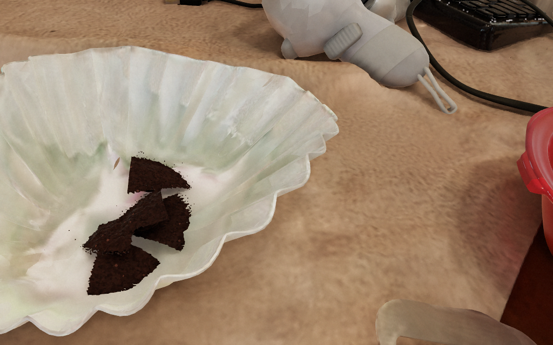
| the spot at pixel (330,149) range from camera | 0.270m. |
| excess range of the spot at pixel (63,103) relative to the spot at pixel (213,288) | 0.035m. |
| extra camera distance the white vr controller at (329,28) compared to the spot at pixel (172,263) | 0.146m. |
| foreground pick, the spot at pixel (368,147) vs the spot at pixel (41,240) | The spot at pixel (41,240). |
| camera-to-spot at pixel (543,130) distance | 0.227m. |
| the white vr controller at (329,28) / the spot at pixel (41,240) distance | 0.235m. |
| estimated 3D distance, the spot at pixel (63,103) to the spot at pixel (172,263) | 0.099m. |
